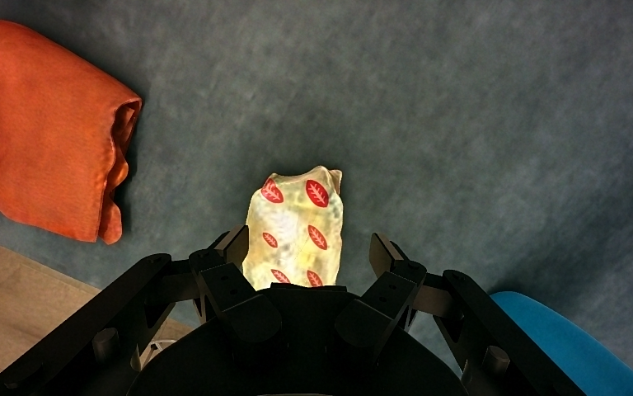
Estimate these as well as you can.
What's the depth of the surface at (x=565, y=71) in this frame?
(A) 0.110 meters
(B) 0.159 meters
(B)
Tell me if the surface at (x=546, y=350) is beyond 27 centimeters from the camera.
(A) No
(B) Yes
(A)
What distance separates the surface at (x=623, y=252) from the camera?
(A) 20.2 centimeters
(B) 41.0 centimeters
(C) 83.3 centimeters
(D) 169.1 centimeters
(A)
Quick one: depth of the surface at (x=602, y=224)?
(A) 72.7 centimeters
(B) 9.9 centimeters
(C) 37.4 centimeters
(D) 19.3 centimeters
(D)
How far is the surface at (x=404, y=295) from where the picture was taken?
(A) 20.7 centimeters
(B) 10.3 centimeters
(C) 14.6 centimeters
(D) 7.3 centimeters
(D)
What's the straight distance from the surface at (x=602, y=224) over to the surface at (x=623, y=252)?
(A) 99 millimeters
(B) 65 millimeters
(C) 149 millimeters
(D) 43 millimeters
(D)
